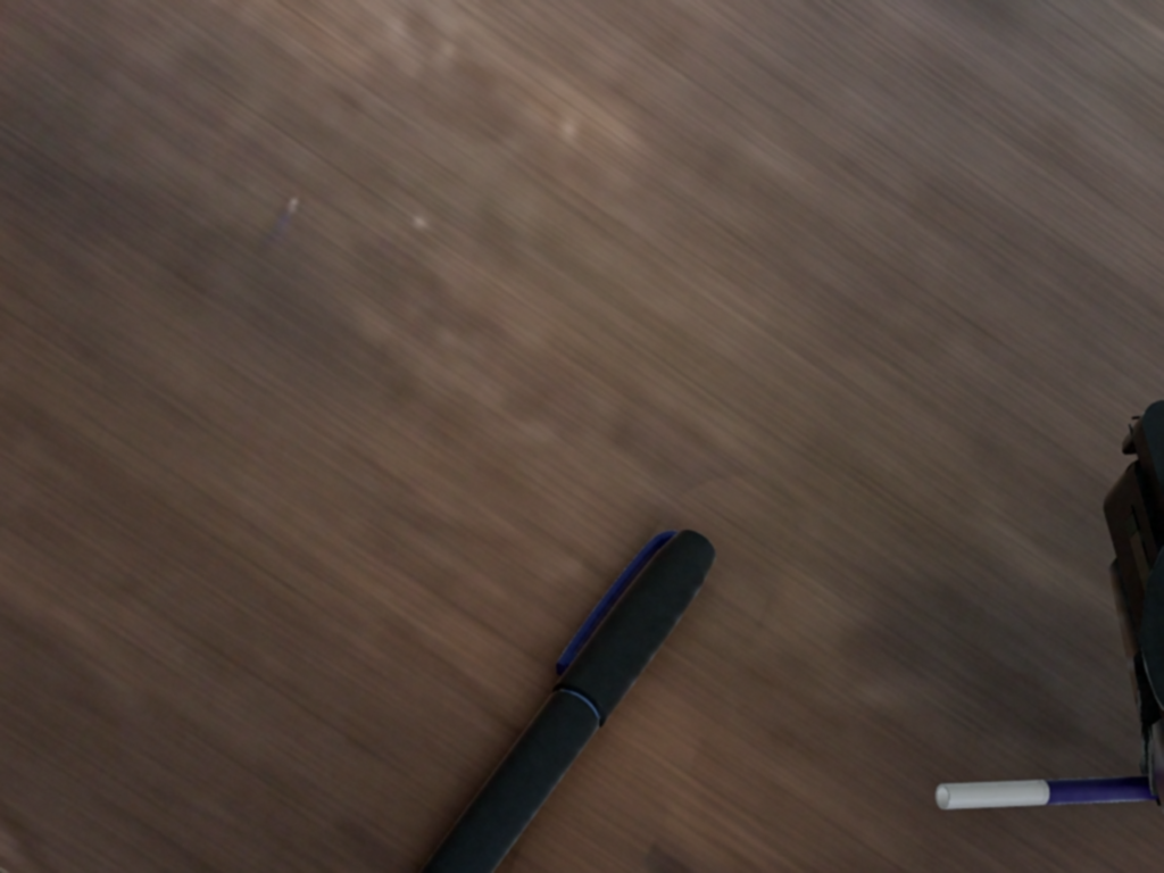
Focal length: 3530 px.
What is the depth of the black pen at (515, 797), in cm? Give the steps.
Physical size ~ 1.2 cm
Edges: (489, 777), (536, 812)
Size in the image = sqrt((536 - 489)**2 + (812 - 777)**2) = 59 px
Distance from the camera = focal length * physical size / size in the image = 3530 * 1.2 / 59 = 71.8 cm
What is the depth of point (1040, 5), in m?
0.92
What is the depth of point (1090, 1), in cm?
93.1
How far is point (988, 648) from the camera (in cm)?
83.1
